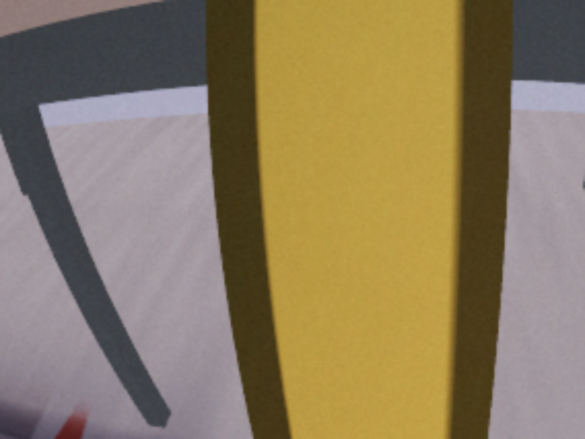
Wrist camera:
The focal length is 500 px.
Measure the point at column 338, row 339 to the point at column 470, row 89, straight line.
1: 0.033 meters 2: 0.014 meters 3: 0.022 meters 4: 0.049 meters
4
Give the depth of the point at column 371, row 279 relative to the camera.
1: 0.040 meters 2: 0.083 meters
2
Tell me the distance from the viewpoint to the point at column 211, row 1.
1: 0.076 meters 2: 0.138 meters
1
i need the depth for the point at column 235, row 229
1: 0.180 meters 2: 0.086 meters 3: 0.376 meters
2
